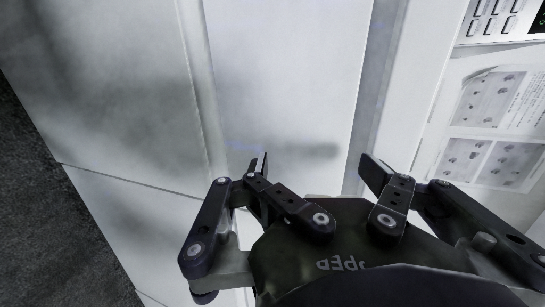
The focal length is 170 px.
Which one is less deep in the scene, pixel 12,206 or the paper notice at 456,166? -> Pixel 12,206.
Work out how far the paper notice at 456,166 is from pixel 306,205. Use cm. -> 87.2 cm.
Is pixel 154,199 farther from the camera than pixel 306,205, or is it the other way around? -> Pixel 154,199.
Looking at this photo, what's the depth of pixel 408,7 (cm)? -> 12.1 cm.
Pixel 492,201 and pixel 279,78: which is further from the camera? -> Pixel 492,201.
Tell me how far into the scene pixel 212,146 sits, measured from the camera. Use cm. -> 26.9 cm.
